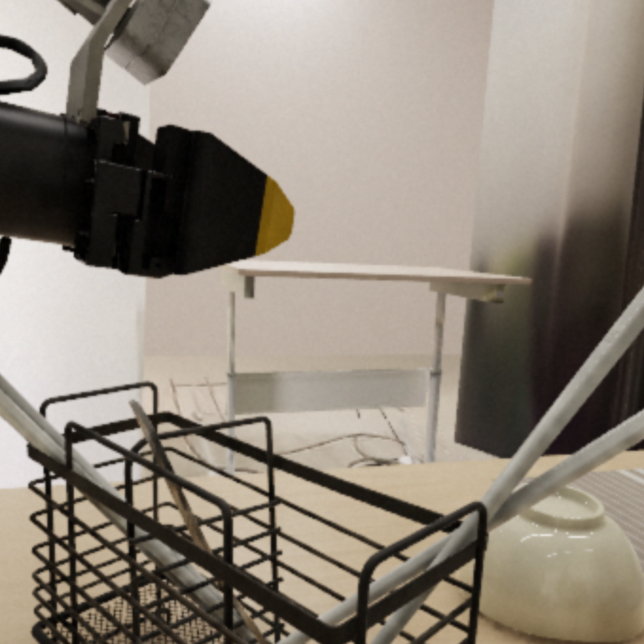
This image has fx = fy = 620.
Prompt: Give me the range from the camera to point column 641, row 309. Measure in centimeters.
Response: 20.7 cm.

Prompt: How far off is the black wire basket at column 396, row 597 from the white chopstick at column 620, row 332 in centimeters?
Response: 11.4 cm.

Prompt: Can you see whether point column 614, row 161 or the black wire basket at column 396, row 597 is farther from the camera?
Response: Point column 614, row 161.

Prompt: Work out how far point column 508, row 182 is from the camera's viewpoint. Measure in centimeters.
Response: 210.4 cm.

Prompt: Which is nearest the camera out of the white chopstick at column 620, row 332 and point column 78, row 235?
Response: The white chopstick at column 620, row 332.

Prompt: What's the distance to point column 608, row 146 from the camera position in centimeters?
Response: 178.5 cm.

